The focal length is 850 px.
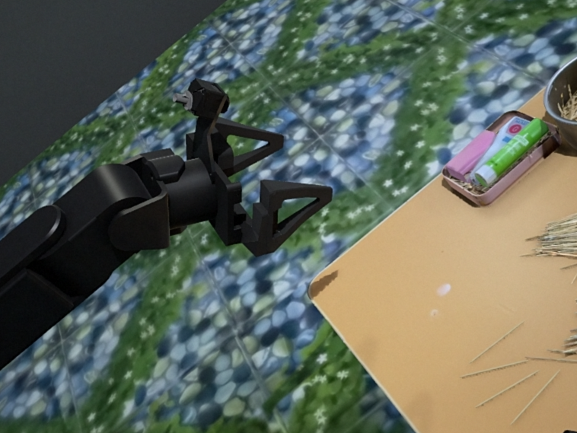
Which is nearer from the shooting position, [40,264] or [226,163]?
[40,264]

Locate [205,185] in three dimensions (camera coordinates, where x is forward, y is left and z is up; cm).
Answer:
(73.3, 7.2, 2.7)

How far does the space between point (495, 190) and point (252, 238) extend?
25.7cm

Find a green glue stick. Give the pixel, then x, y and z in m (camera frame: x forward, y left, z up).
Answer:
(521, 138), at (0.828, -0.227, 0.076)

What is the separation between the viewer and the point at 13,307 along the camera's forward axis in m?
0.703

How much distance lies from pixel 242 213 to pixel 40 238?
0.176m

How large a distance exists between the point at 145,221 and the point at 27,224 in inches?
4.02

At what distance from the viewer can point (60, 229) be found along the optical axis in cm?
69.6

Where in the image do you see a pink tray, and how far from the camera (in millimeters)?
(498,190), 831 millimeters

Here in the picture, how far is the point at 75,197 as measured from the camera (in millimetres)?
721

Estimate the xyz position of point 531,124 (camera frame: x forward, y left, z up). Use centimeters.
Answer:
(83.2, -23.8, 9.0)

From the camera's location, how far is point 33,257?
69.4 cm

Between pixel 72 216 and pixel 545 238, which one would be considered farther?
pixel 545 238

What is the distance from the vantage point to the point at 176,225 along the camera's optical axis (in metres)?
0.738

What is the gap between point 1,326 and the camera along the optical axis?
708mm

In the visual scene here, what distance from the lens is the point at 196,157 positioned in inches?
29.73

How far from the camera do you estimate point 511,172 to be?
0.828 metres
